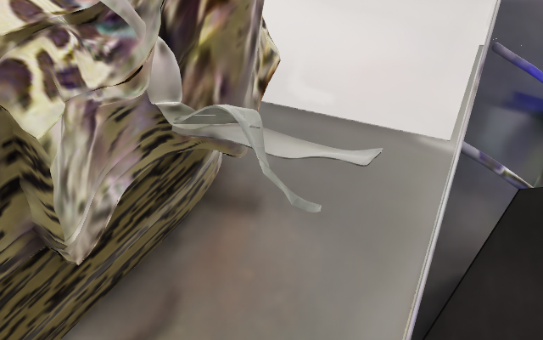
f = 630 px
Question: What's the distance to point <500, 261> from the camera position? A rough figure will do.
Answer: 91 cm

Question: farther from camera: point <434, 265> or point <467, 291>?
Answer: Point <434, 265>

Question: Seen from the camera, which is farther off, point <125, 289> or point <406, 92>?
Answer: Point <406, 92>

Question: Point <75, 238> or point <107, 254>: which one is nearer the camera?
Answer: Point <75, 238>

